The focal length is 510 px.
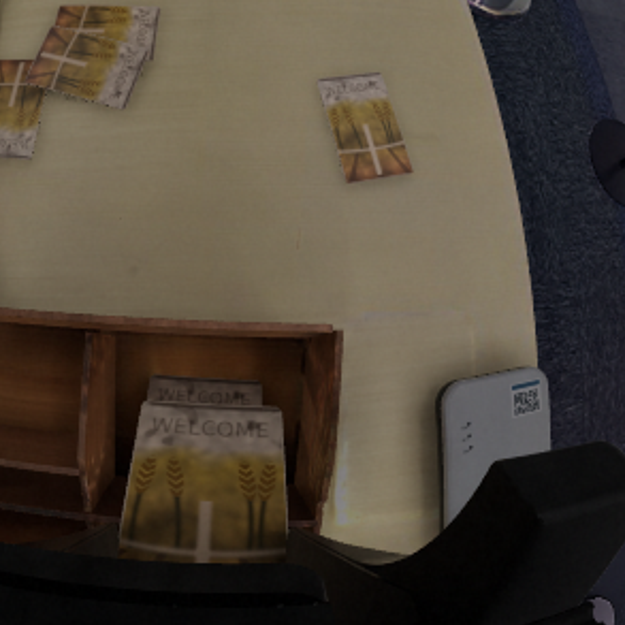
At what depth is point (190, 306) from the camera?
322 mm

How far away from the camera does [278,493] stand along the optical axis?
16.8cm

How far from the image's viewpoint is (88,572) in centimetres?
3.4

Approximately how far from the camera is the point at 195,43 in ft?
1.105

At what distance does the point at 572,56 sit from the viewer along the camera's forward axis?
134.0 cm

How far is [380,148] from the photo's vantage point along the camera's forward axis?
0.354 meters

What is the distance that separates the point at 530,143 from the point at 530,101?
0.453ft

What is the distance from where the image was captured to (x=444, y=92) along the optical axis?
373 mm

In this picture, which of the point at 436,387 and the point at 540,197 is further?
the point at 540,197

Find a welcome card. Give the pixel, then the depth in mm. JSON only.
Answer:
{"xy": [376, 135], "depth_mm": 355}

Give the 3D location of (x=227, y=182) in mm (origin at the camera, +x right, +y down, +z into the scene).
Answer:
(-57, -88, 333)

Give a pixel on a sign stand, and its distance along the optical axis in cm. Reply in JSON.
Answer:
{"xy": [623, 184], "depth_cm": 131.5}

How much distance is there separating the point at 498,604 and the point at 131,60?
37.8 cm

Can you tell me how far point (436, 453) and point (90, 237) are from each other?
11.02 inches

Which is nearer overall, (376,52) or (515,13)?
(376,52)

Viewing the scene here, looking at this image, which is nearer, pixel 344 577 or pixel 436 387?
pixel 344 577

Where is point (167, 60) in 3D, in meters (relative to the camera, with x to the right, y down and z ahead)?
(-0.104, -0.186, 0.332)

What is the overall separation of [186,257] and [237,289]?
4.0 centimetres

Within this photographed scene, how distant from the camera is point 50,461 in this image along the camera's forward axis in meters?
0.177
